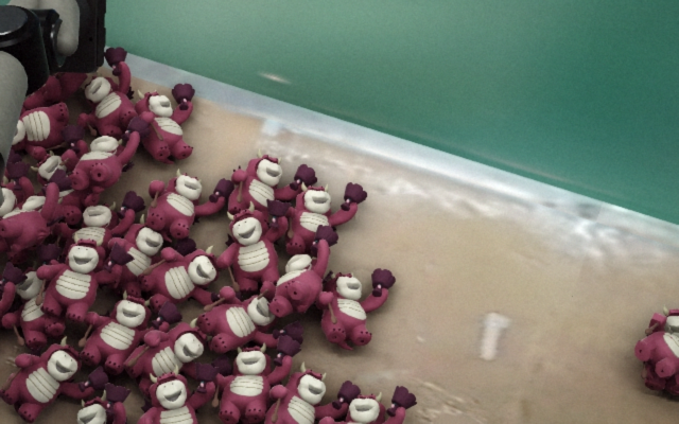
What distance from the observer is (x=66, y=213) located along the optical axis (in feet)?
4.775

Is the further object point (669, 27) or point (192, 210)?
point (669, 27)

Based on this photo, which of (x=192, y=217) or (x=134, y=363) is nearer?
(x=134, y=363)

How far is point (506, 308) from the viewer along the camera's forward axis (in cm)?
144.7

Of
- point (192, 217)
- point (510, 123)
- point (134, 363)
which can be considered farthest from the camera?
point (510, 123)

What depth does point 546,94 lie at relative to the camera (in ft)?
5.154

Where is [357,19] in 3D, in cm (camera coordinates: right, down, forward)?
(1.8, -19.8, 161.4)

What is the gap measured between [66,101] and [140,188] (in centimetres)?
12.7

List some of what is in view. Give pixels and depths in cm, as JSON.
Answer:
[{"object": "toy", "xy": [250, 233], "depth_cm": 143.1}]

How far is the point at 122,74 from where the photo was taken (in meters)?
1.520

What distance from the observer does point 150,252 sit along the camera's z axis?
4.710 feet

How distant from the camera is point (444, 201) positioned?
1.502 meters

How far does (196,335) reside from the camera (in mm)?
1396

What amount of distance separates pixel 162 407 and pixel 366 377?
0.610 feet

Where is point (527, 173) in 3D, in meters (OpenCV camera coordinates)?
(0.183, -0.038, 1.525)

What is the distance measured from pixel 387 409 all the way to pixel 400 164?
276mm

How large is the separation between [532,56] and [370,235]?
0.269 metres

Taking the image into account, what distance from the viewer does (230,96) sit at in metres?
1.559
